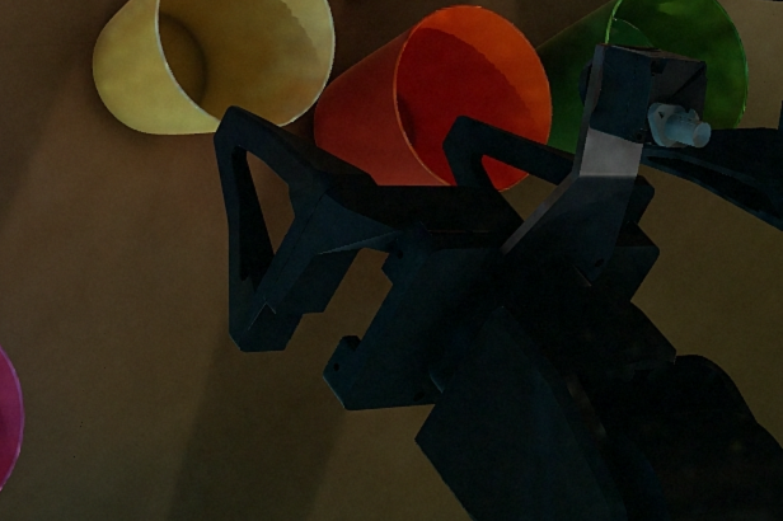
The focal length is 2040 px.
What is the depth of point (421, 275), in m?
0.592
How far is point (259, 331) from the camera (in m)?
0.621
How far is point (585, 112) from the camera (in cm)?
59.2
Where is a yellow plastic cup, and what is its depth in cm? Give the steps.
Position in the image: (173, 56)
Endpoints: (96, 41), (332, 21)
Size in the image = √((332 − 96)² + (41 − 21)²) = 237 px
Real size ≈ 9.5 cm
Depth = focal length × real size ÷ size in the image = 2040 × 9.5 ÷ 237 = 81.8 cm
